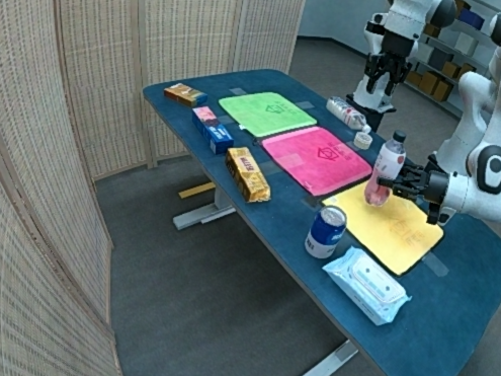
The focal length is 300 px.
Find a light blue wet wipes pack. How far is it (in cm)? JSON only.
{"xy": [368, 288], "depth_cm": 53.5}
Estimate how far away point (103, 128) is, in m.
1.351
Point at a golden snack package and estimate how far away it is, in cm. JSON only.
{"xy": [235, 163], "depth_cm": 73.6}
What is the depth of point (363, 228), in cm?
72.7
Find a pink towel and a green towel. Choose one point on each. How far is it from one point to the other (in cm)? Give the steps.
Pink towel: at (343, 166), depth ≈ 90.4 cm
Green towel: at (252, 120), depth ≈ 99.2 cm
Gap across the image ≈ 34.1 cm
Depth gap = 99.2 - 90.4 = 8.8 cm
Straight-line distance = √(gap across the image² + depth gap²) = √(34.1² + 8.8²) = 35.2 cm
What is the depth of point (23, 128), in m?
0.457
